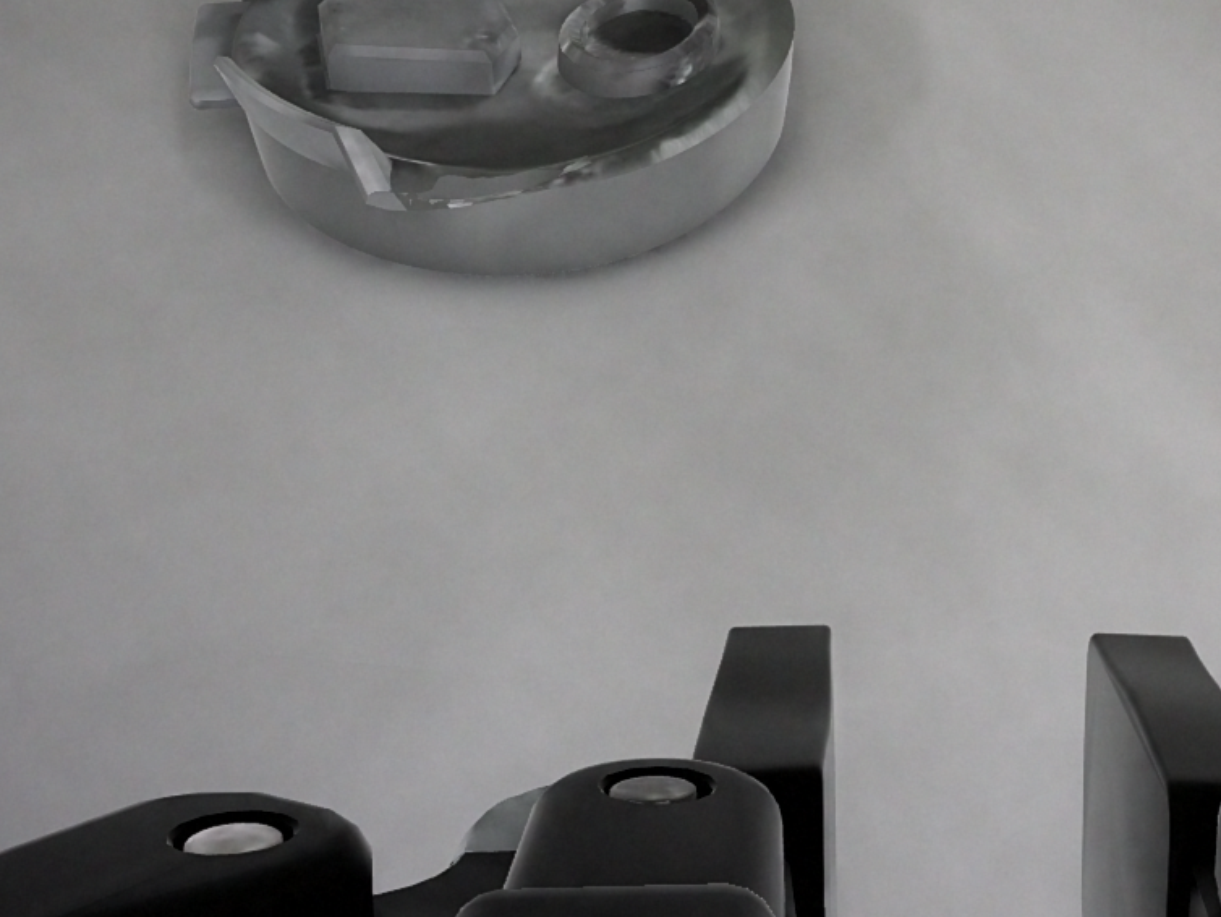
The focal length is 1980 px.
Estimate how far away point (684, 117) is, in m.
0.29
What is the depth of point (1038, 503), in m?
0.26
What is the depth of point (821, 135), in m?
0.31
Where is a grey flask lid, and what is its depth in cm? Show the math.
Position in the image: (497, 132)
Edges: (189, 79), (790, 79)
Size in pixels = 790 - 189 = 601 px
Real size ≈ 9.0 cm
Distance from the camera = focal length · real size / size in pixels = 1980 · 9.0 / 601 = 29.7 cm
